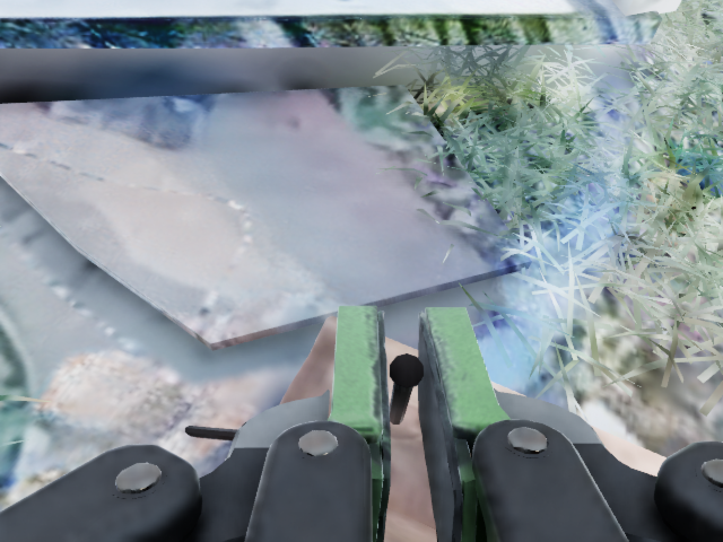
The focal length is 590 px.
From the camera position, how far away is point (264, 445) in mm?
76

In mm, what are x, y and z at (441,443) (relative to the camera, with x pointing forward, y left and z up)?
(76, -10, -22)

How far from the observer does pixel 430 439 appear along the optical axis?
0.091 metres

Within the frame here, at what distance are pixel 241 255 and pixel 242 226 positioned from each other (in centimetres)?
1.3

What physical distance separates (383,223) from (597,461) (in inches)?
6.27

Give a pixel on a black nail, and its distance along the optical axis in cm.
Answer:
(404, 381), 9.2 cm

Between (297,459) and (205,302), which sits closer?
(297,459)

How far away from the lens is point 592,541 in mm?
54

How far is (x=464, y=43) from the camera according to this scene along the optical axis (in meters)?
0.236

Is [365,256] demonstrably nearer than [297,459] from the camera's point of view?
No

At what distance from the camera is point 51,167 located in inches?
9.06

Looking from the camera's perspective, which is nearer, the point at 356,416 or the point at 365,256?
the point at 356,416

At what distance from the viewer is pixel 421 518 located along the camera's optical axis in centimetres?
11.3

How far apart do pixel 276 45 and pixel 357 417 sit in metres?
0.188

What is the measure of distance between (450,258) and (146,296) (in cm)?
10.7

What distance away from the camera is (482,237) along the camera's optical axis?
222 mm

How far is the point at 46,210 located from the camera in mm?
219

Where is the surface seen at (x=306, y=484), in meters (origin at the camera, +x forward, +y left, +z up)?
(0.060, 0.006, -0.022)
